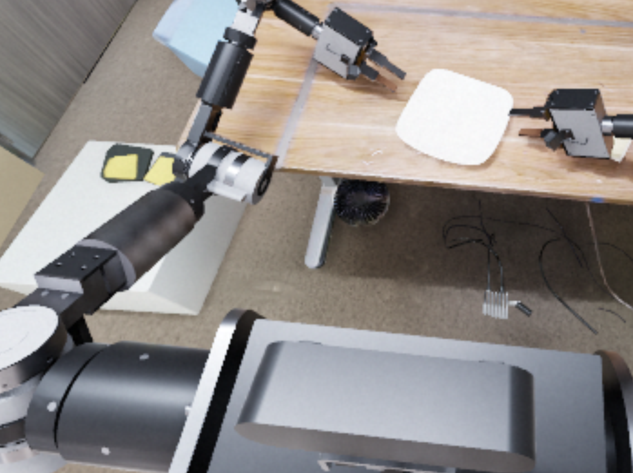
[request] quick q: the white plate at (454,113) under 40 centimetres from the cam?
[reply] no
[request] Estimate how far from the lens pixel (225,80) is. Tell me briefly.
[reply] Maybe 87.7 centimetres.
[request] Estimate the distance from the camera to the round black grille at (360,200). Tell me briefly.
[reply] Approximately 179.4 centimetres.
[request] How much deeper does pixel (4,299) sit in the image than pixel (58,227)? Tell me briefly.
[reply] Looks like 34.5 centimetres.
[request] Determine the additional camera distance of pixel (184,151) over pixel (173,205). Tell me briefly.
[reply] 12.1 centimetres, approximately.
